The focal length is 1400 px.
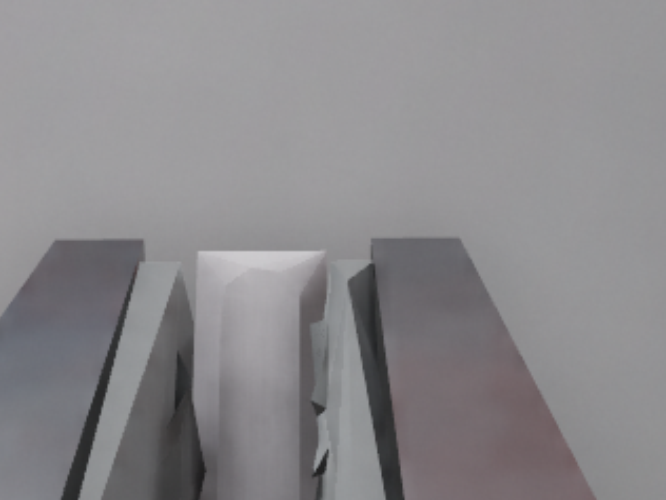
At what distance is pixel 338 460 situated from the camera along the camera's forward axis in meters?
0.053

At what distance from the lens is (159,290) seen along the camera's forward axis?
0.210 ft

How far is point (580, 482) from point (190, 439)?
0.080ft

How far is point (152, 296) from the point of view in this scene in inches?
2.49

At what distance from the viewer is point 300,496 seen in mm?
70

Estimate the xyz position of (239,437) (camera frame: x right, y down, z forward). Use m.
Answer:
(-0.005, 0.009, 0.070)

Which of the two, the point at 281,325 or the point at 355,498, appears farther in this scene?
the point at 281,325

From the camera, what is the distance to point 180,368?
62 millimetres

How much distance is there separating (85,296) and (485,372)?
0.019 metres

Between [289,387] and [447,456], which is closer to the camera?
[447,456]

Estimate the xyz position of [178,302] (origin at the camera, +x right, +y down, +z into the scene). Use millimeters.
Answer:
(-7, 2, 65)

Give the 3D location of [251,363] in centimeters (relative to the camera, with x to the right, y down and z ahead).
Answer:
(-0.4, 0.6, 7.1)

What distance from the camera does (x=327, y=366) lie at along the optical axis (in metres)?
0.064

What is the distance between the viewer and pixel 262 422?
0.071 metres

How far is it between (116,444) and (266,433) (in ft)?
0.068

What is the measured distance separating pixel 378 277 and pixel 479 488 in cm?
1.9

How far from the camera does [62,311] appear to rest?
6.0cm

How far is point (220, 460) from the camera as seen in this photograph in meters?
0.070
